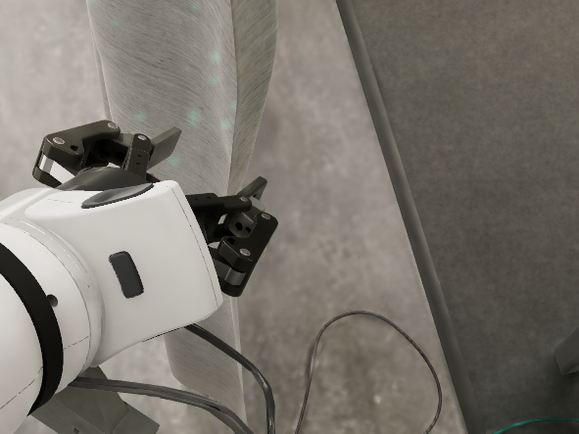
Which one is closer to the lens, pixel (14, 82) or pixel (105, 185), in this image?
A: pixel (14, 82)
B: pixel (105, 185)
B: pixel (105, 185)
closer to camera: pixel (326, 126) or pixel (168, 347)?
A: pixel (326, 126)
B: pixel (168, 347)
B: pixel (168, 347)
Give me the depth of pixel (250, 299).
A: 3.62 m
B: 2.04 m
B: 2.04 m
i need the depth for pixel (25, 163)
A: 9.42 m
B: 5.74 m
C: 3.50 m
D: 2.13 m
D: 2.13 m
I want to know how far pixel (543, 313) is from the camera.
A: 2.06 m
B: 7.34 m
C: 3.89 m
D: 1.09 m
A: 2.06 m
